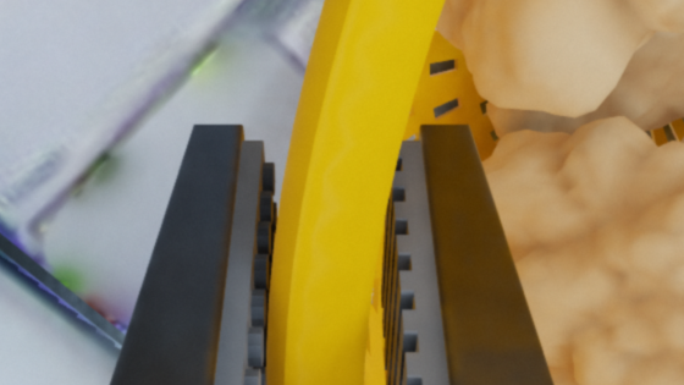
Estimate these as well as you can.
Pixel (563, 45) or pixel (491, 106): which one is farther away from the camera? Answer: pixel (491, 106)
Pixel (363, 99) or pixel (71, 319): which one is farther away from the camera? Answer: pixel (71, 319)
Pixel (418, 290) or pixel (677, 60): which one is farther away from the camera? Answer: pixel (677, 60)
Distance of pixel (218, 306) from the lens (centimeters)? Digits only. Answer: 6.9
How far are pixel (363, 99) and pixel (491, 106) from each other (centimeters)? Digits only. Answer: 13.2
